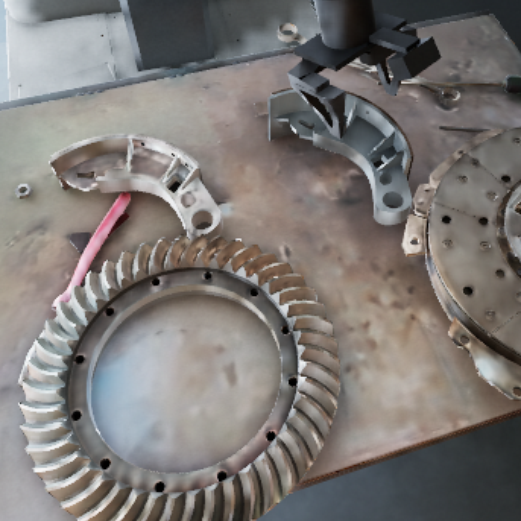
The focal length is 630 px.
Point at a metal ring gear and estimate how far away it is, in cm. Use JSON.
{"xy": [248, 485], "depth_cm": 50.7}
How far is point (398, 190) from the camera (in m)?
0.677
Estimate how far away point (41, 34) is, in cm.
101.7
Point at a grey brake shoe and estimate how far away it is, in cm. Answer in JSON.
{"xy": [157, 160], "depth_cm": 69.5}
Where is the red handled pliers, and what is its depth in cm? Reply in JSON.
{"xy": [120, 217], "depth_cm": 68.5}
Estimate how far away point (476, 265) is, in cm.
60.2
